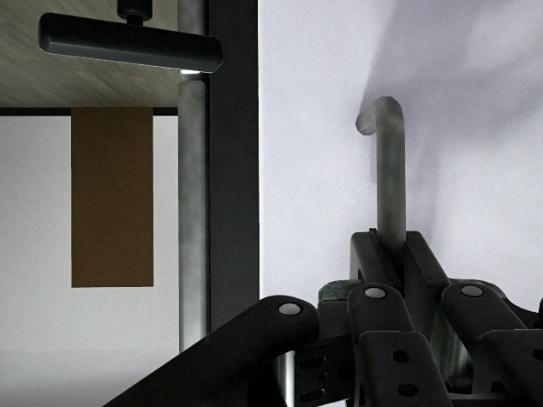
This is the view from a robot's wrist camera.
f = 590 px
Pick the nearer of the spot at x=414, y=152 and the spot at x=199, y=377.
spot at x=199, y=377
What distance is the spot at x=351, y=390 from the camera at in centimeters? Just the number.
12.3
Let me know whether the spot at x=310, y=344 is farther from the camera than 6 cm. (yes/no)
yes
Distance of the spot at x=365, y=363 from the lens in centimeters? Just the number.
9.5
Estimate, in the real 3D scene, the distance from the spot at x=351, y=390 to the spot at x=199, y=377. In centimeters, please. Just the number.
3.9
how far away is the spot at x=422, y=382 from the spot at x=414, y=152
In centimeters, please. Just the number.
11.6
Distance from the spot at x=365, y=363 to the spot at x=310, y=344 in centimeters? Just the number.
2.4
